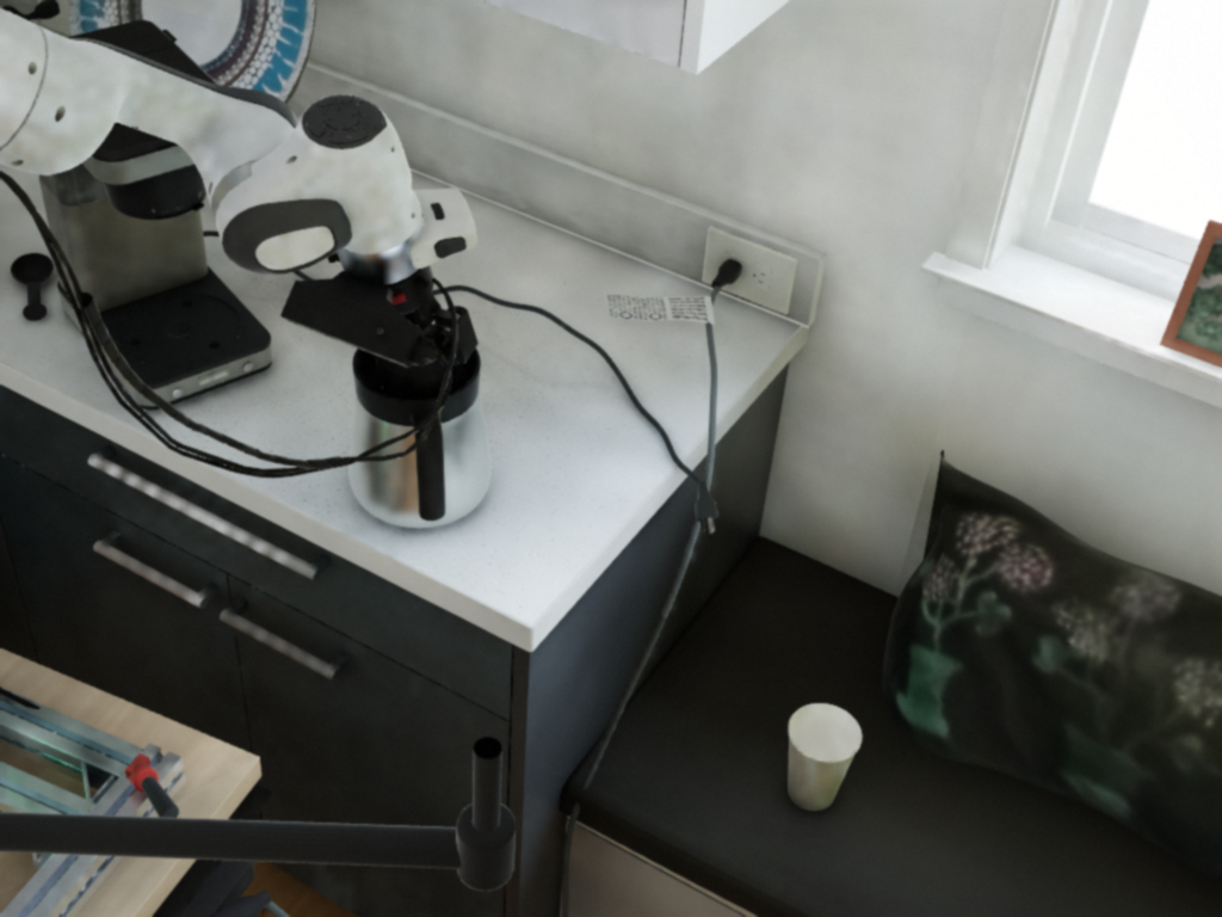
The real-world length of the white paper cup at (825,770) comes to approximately 0.13 m.
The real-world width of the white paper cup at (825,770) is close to 0.08 m.
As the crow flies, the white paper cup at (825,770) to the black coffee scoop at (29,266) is 1.17 m.
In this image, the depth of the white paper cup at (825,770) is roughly 1.87 m.
